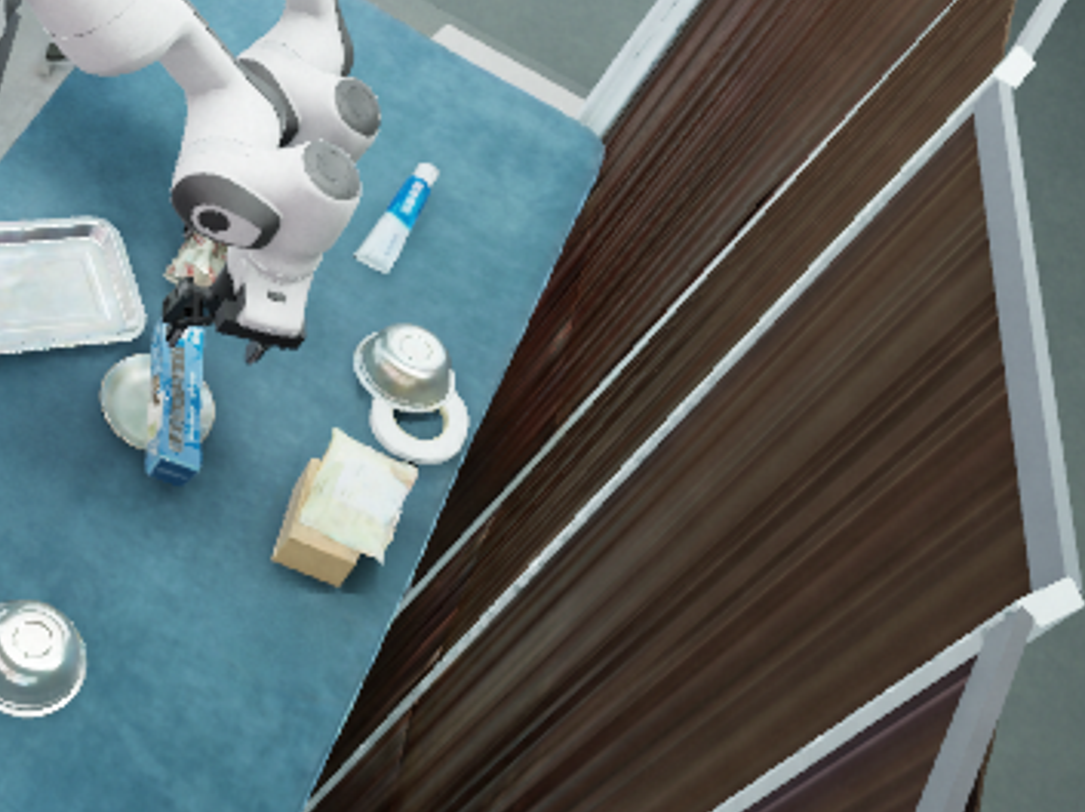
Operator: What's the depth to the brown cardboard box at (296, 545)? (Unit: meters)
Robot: Approx. 2.09 meters
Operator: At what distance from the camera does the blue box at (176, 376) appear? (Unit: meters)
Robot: Approx. 2.16 meters
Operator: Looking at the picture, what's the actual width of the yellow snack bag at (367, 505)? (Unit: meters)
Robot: Approx. 0.11 meters
